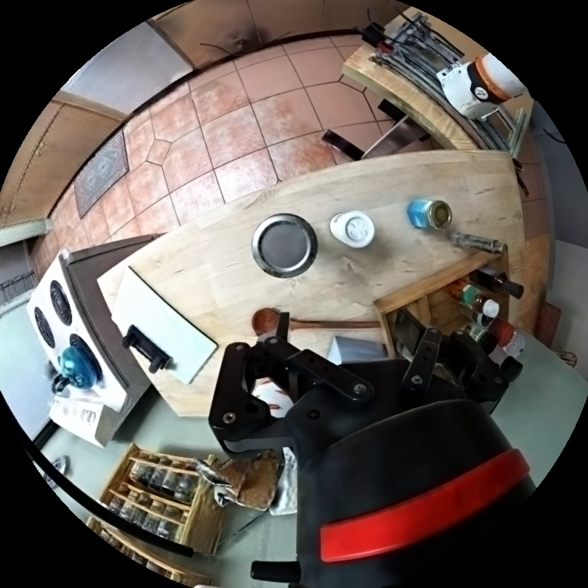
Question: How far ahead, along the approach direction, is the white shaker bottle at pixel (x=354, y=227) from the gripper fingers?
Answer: ~12.5 centimeters

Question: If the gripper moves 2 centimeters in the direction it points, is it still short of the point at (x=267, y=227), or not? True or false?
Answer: true

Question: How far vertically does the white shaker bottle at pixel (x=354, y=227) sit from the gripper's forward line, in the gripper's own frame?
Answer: 6.5 centimeters up

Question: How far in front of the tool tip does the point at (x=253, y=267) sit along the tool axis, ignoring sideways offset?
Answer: ~23.7 centimeters

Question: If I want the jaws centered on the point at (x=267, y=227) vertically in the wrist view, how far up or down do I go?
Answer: 6.7 centimeters up

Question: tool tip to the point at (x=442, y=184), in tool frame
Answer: 26.0 centimeters to the right / 17.0 centimeters up / 23.1 centimeters forward

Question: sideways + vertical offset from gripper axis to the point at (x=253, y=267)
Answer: 12.2 centimeters to the left / 1.9 centimeters down

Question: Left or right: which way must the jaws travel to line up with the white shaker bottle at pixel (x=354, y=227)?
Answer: right

